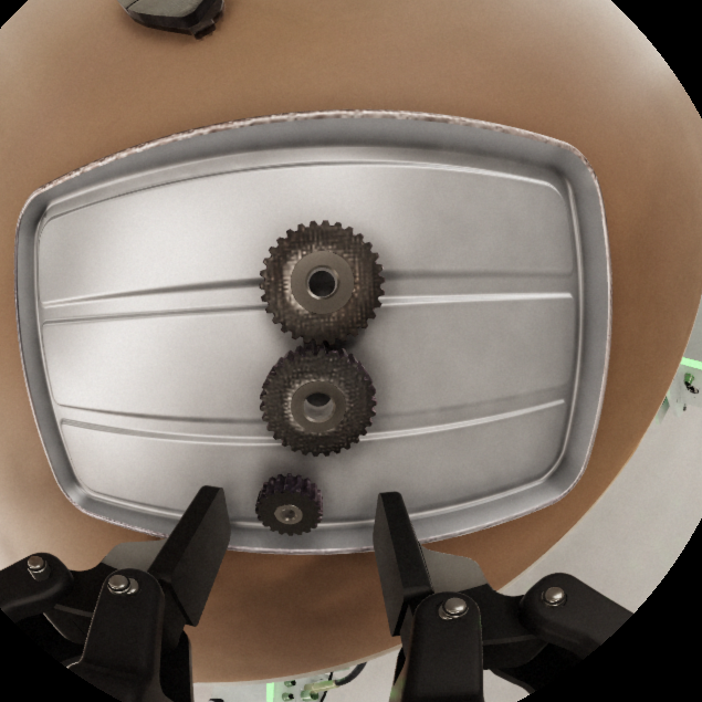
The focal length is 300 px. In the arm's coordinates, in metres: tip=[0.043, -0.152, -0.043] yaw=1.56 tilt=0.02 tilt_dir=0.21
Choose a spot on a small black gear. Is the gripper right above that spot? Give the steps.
Small black gear: at (286, 496)
Going straight down, the gripper lands at: (301, 500)
Gap right in the image ≈ -0.004 m
Gap up in the image ≈ 0.002 m
Image right, in the arm's axes = (cos(yaw), sin(yaw)) = (cos(1.56), sin(1.56)) = (0.011, 1.000)
Image up, in the arm's axes = (-sin(yaw), cos(yaw)) = (-1.000, 0.011)
Move = gap right × image right + gap up × image up = -0.004 × (0.011, 1.000) + 0.002 × (-1.000, 0.011) = (-0.002, -0.004) m
Goal = tip + move = (0.043, -0.152) + (-0.002, -0.004) = (0.041, -0.156) m
Length of the move = √((-0.002)² + (-0.004)²) = 0.004 m
Lined up (within 0.02 m)? 0.004 < 0.02, so yes
